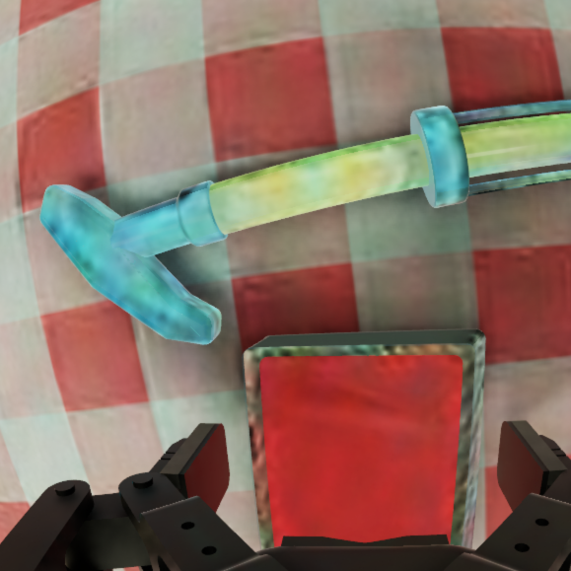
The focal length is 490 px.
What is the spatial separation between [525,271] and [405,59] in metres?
0.08

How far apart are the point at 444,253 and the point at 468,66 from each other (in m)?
0.07

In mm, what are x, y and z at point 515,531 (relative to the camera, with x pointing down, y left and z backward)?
(40, -37, -66)

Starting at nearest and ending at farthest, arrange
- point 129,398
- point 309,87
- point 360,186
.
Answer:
point 360,186 < point 309,87 < point 129,398

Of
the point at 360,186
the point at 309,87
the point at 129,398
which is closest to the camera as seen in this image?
the point at 360,186

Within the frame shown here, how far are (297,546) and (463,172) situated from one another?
103 millimetres

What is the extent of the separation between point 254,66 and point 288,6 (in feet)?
0.08

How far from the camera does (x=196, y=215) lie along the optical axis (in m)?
0.14

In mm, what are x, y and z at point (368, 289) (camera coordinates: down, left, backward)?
(1, -27, -161)

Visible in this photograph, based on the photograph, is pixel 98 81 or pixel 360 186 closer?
pixel 360 186

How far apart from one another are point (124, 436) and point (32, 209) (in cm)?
9.7

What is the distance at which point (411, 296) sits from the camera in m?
0.16

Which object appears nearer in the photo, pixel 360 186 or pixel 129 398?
pixel 360 186

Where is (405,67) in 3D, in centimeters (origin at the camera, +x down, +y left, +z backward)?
(-7.5, -3.8, -15.2)

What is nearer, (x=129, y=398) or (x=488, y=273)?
(x=488, y=273)

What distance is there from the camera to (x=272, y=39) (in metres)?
0.16

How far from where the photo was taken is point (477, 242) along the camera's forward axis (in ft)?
0.51

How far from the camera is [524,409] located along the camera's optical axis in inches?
6.17

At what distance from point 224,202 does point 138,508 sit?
0.284ft

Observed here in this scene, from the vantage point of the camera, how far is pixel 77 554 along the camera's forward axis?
9.5cm

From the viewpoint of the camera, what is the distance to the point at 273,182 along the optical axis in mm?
139

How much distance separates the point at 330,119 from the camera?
0.16 m

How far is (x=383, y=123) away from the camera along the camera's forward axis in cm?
15.5
